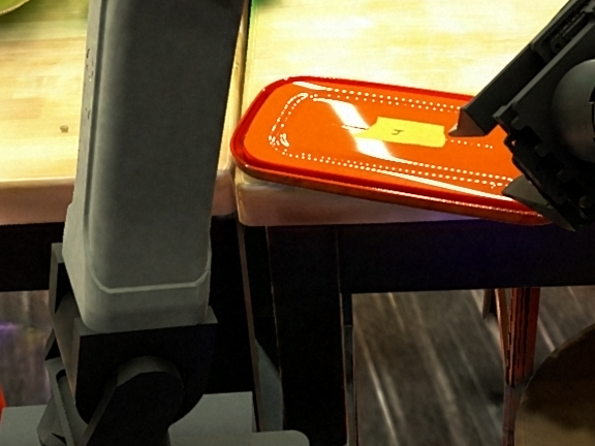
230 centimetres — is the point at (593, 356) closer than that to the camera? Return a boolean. True
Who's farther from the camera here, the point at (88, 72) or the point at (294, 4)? The point at (294, 4).
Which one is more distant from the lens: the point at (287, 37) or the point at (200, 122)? The point at (287, 37).
